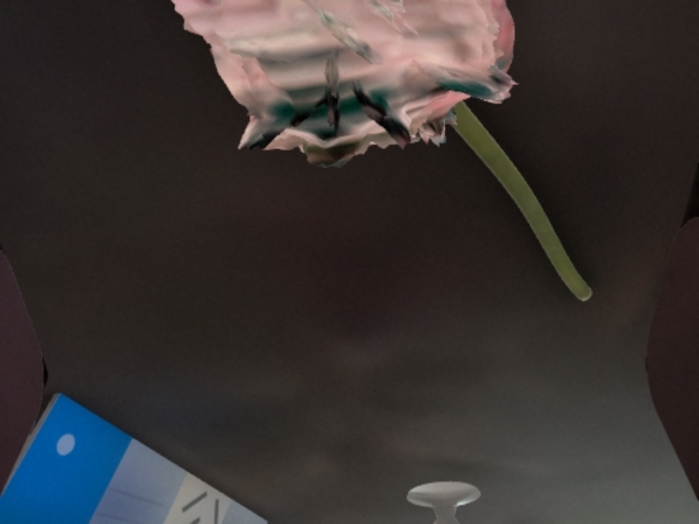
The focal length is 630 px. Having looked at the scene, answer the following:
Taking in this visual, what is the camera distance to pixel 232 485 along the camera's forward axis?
0.450 m

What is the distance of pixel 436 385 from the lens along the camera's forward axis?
327mm

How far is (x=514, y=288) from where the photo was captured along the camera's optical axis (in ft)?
0.844

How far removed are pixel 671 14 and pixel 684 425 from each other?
0.404 ft

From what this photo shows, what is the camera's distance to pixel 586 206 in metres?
0.218

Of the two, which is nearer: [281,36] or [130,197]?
[281,36]

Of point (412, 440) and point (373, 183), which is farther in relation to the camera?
point (412, 440)

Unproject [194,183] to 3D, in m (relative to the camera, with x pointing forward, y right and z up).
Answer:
(0.207, -0.051, 0.026)

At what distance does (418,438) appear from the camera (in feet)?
1.262

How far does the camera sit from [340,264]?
0.243m

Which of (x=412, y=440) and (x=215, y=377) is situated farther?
(x=412, y=440)

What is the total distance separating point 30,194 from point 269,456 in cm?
25.1

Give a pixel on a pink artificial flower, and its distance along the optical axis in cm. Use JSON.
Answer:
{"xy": [395, 94], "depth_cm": 11.4}

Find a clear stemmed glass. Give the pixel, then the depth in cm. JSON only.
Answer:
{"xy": [444, 501], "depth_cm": 45.5}

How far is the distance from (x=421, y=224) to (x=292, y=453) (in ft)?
0.760

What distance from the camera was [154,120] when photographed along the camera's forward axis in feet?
0.609

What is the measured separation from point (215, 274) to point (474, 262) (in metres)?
0.101

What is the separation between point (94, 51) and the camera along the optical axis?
0.547ft

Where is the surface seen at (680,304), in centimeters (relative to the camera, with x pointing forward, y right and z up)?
(8.0, 4.2, -0.5)
